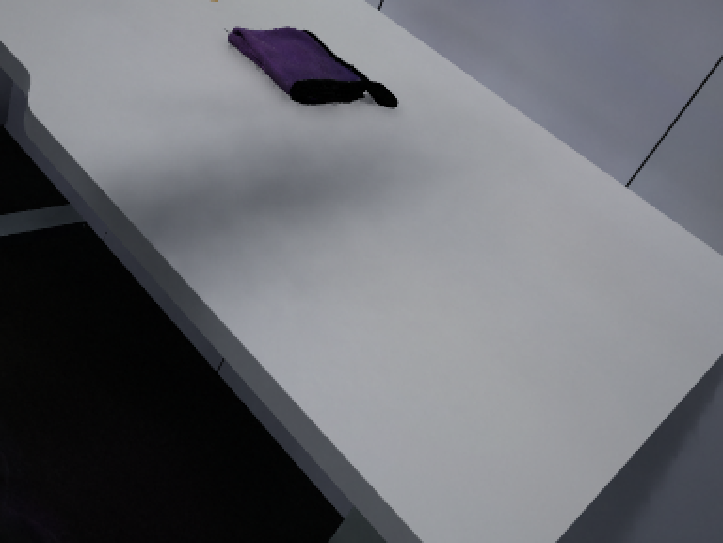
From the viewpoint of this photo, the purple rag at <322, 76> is 66.9 cm away.
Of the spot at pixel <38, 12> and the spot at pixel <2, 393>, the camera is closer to the spot at pixel <38, 12>.
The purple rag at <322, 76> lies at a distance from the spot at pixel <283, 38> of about 7.1 cm.
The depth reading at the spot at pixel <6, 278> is 135.8 cm.
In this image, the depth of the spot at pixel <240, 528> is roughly 116.4 cm.
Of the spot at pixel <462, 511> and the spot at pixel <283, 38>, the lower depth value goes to the spot at pixel <462, 511>.
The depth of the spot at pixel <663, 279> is 67.5 cm.
